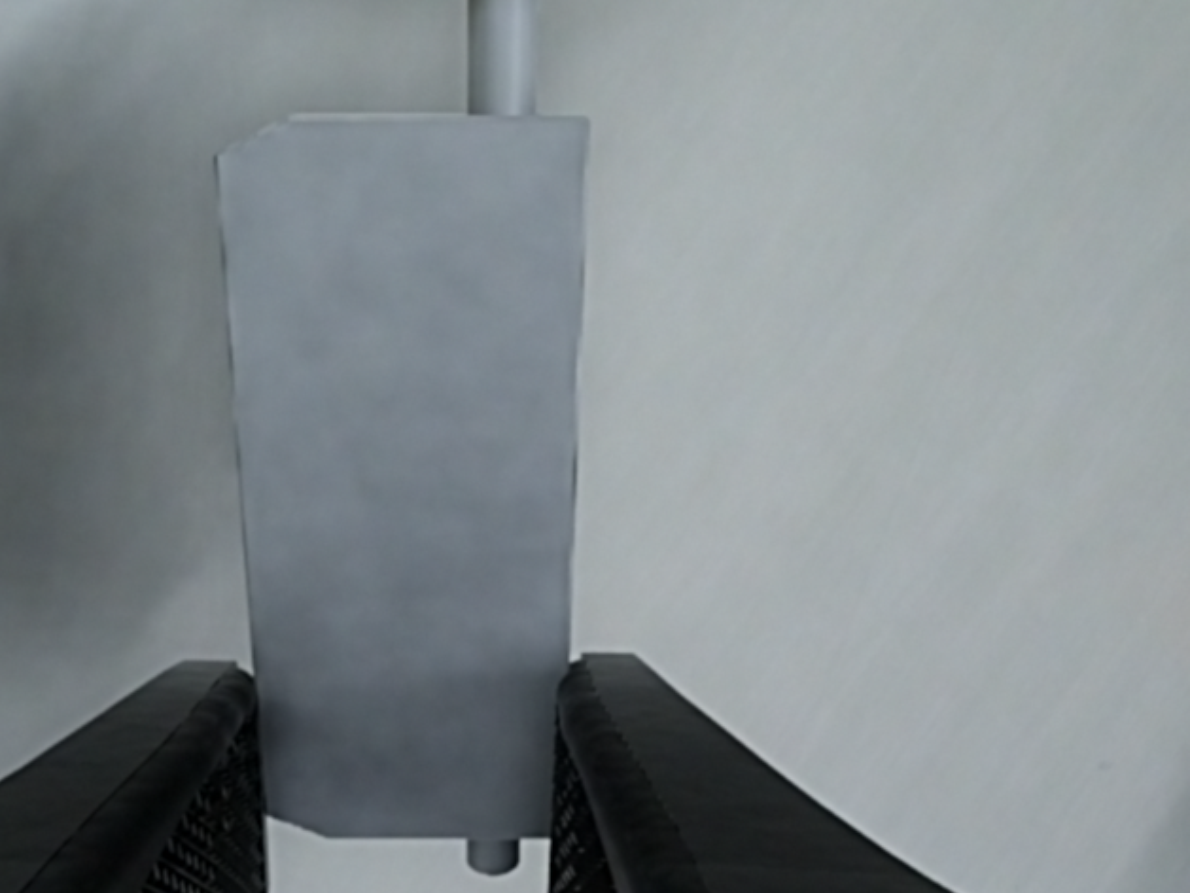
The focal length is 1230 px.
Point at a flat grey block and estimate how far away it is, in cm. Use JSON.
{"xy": [394, 456], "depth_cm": 7.7}
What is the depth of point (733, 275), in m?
0.146
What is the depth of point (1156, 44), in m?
0.176
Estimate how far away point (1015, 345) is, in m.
0.183
